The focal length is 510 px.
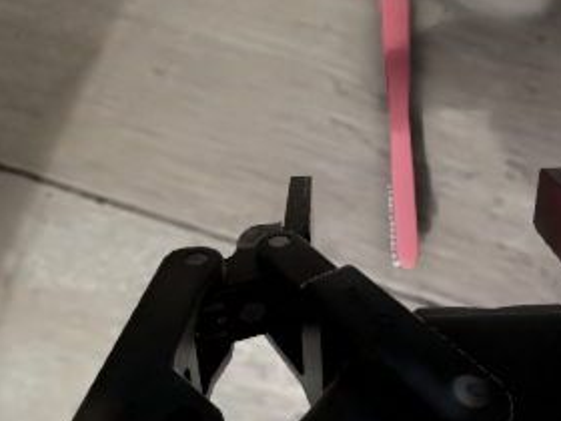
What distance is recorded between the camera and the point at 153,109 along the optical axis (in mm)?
243

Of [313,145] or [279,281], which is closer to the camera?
[279,281]

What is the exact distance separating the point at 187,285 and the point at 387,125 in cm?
15.4

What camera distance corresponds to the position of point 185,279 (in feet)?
0.359

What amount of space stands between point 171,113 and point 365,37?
0.323ft

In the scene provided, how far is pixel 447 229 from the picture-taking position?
0.770 ft

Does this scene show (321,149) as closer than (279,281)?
No

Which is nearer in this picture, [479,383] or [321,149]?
[479,383]

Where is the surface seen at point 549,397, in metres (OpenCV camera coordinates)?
(0.041, 0.028, 0.078)

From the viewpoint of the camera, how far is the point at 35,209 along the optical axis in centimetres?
25.4

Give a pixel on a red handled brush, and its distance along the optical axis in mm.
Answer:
(401, 249), 213 mm

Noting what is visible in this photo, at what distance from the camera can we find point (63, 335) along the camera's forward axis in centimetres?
25.8

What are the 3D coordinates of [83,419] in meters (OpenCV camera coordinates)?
(-0.028, 0.029, 0.080)

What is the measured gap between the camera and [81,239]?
0.830 ft

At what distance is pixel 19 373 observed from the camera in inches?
10.33

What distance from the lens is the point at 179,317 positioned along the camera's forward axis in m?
0.099

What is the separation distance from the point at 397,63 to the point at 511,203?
0.084 m

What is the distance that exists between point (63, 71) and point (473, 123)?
196 mm
